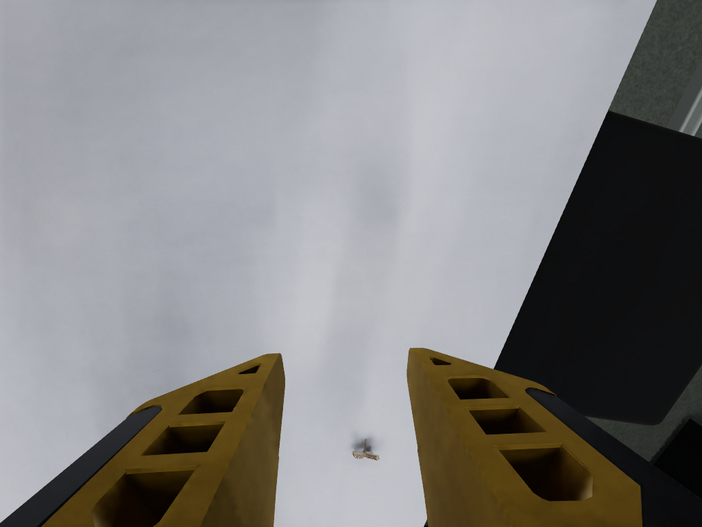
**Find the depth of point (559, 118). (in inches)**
The depth is 5 in.

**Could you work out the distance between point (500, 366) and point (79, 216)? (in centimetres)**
45 cm or so.

